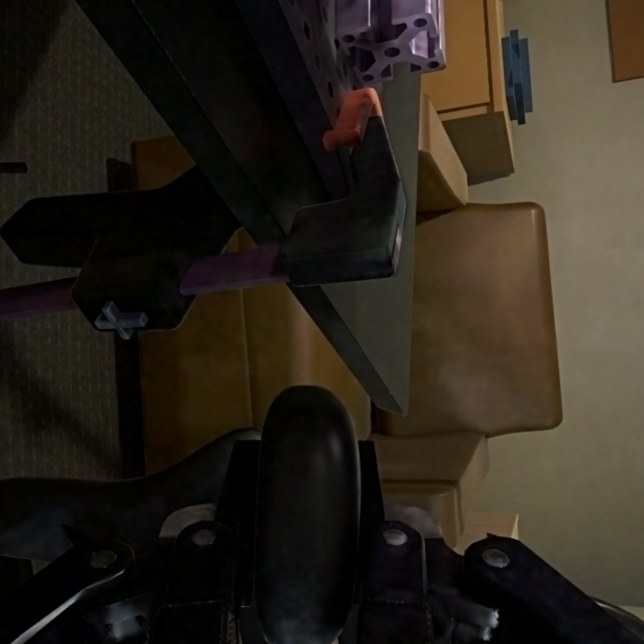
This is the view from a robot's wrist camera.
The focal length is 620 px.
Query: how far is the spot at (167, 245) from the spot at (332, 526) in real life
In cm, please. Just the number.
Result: 13.8
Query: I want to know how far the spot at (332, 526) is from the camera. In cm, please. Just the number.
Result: 12.2
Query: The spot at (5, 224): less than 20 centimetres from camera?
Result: nope
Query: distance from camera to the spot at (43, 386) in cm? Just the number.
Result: 107.8
